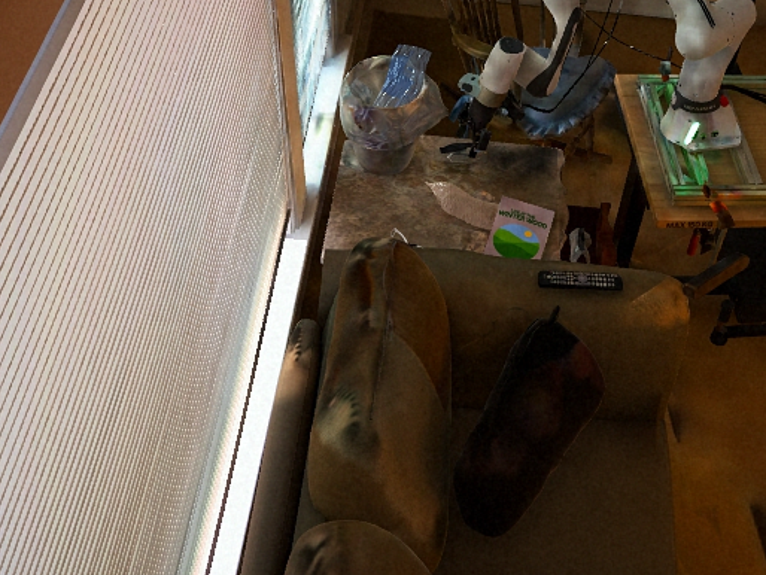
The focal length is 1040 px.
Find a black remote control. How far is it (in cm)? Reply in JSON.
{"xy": [577, 283], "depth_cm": 252.5}
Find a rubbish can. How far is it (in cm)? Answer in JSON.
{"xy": [391, 136], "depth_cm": 276.9}
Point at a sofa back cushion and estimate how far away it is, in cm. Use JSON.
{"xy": [406, 428], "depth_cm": 215.6}
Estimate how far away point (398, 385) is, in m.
2.18
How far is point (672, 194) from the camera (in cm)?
273.7
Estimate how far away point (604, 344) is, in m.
2.52
